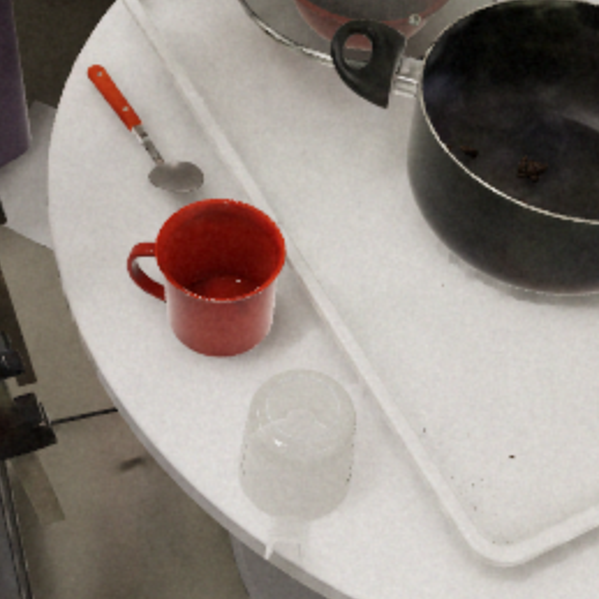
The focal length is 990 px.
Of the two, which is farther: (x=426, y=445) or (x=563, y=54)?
(x=563, y=54)

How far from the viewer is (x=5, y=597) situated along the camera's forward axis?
0.52 meters

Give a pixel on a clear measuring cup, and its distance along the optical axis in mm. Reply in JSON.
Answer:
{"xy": [294, 403], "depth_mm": 624}

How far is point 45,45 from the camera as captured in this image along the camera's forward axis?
6.762 ft

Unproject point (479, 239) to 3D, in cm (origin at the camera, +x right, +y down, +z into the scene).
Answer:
(13.5, -4.4, 74.7)

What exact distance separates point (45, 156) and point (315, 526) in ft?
4.50

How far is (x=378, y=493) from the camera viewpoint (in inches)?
26.74

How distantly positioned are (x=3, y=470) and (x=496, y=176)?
34.67 inches

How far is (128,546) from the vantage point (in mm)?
1426

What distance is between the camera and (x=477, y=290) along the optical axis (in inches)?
30.98

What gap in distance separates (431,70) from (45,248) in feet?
3.55

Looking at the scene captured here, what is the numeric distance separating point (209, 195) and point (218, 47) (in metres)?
0.18

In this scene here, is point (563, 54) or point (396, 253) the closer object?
point (396, 253)

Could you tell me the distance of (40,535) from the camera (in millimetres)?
1428

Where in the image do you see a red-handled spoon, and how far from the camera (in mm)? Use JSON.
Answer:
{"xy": [109, 91], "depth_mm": 884}

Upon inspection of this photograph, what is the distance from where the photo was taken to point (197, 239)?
74.0 centimetres

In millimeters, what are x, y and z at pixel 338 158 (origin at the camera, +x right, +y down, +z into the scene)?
(34, -120, 863)

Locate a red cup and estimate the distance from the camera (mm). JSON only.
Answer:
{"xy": [218, 264], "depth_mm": 771}

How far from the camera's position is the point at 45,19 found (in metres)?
2.11
